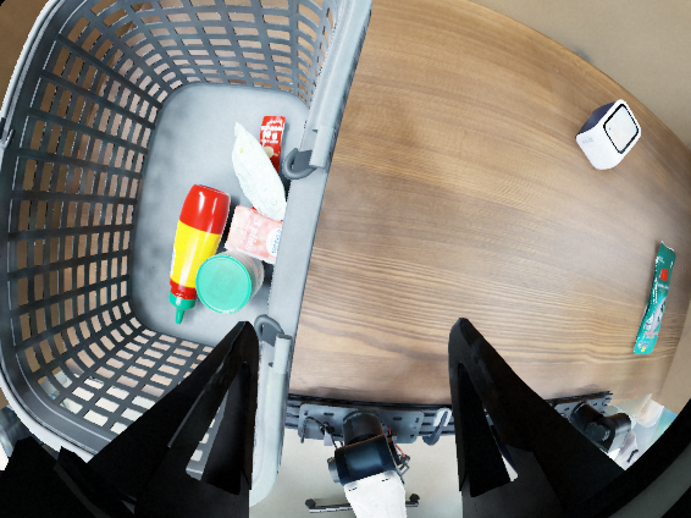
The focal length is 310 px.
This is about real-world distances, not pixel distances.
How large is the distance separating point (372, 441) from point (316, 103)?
0.360m

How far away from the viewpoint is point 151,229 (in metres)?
0.384

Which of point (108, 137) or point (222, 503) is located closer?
point (222, 503)

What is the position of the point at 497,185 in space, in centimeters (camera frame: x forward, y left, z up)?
(44.0, -24.0, 12.0)

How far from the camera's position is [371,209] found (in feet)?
1.413

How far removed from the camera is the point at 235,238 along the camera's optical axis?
357 mm

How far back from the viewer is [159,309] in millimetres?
398

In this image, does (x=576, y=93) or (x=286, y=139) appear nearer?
(x=286, y=139)

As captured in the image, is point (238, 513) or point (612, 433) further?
point (612, 433)

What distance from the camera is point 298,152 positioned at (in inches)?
5.98

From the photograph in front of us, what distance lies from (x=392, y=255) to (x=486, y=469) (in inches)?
14.60

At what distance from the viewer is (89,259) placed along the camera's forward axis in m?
0.281

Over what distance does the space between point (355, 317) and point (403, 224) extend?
152mm

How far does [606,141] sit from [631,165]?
19.0 centimetres

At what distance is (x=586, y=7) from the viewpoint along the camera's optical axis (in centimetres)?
28.3

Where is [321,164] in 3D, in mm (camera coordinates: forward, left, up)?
(146, 12, 46)

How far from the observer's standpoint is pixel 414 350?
46.2cm
